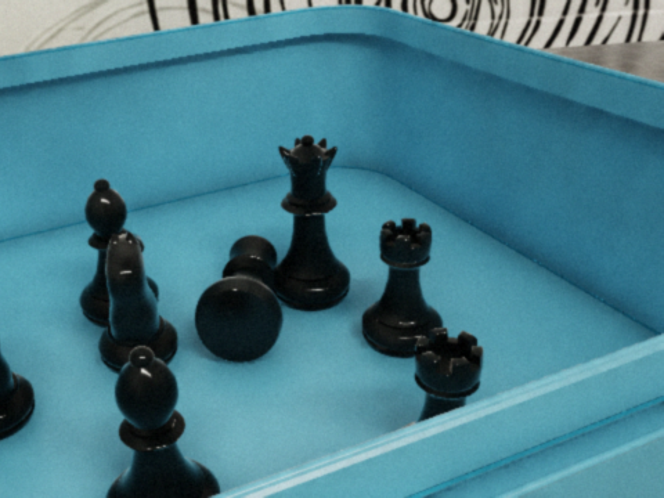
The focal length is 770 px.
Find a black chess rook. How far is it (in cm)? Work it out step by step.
Position in the image: (437, 360)
Opposite edges: (415, 376), (479, 385)
Size in the image = sqrt((479 - 415)**2 + (385 - 376)**2) = 65 px
Actual size ~ 1.1 cm
Depth = focal length * actual size / size in the image = 770 * 1.1 / 65 = 13.0 cm
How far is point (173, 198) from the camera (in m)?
0.26
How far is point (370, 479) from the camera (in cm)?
6.8
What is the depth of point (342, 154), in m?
0.27
